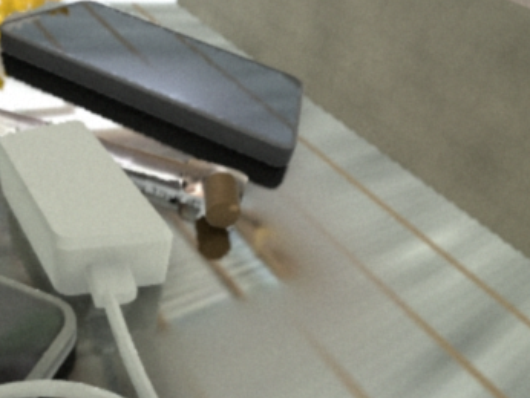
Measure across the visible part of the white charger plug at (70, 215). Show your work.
Real size ~ 3.7 cm
Edge pixels: (29, 240), (130, 180)
Apparent size = sqrt((130 - 29)**2 + (240 - 180)**2) = 117 px
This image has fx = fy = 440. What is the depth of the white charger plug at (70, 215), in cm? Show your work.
Depth = focal length * real size / apparent size = 440 * 3.7 / 117 = 13.9 cm
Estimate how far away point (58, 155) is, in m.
0.146
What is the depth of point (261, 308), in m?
0.149
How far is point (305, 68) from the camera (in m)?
0.317
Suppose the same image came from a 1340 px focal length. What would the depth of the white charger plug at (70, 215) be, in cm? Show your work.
Depth = focal length * real size / apparent size = 1340 * 3.7 / 117 = 42.4 cm
